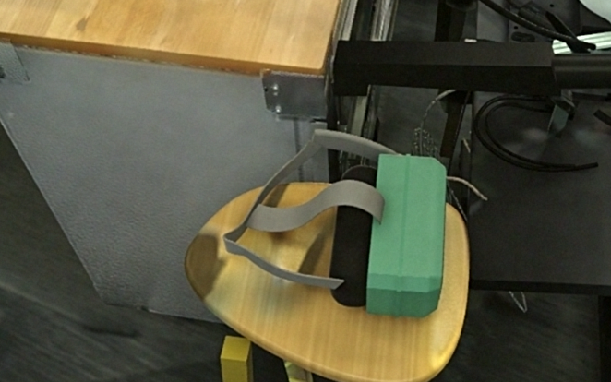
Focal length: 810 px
please estimate depth for the headset near (395, 240)
A: 366.1 cm
B: 220.0 cm
C: 132.2 cm
D: 79.5 cm
Answer: D
Less than 50 cm from the camera: is that where the point at (156, 161) is?
A: No
B: Yes
Answer: A
Could you figure out which of the point at (86, 299) and the point at (166, 95) is farther away?
A: the point at (86, 299)
B: the point at (166, 95)
Answer: A
Depth estimate for the point at (182, 159), please.
A: 113.2 cm
B: 56.0 cm
C: 228.6 cm
D: 27.7 cm
Answer: A
Could you check which is nearer to the camera, the point at (471, 197) or the point at (448, 267)?
A: the point at (471, 197)
B: the point at (448, 267)
Answer: B
Between the point at (156, 161) and the headset near (395, 240), how far is it?
A: 185.2 cm
B: 93.3 cm
C: 47.0 cm
Answer: C
Find the depth of the point at (495, 244).
A: 96.1 cm
B: 157.1 cm
Answer: A
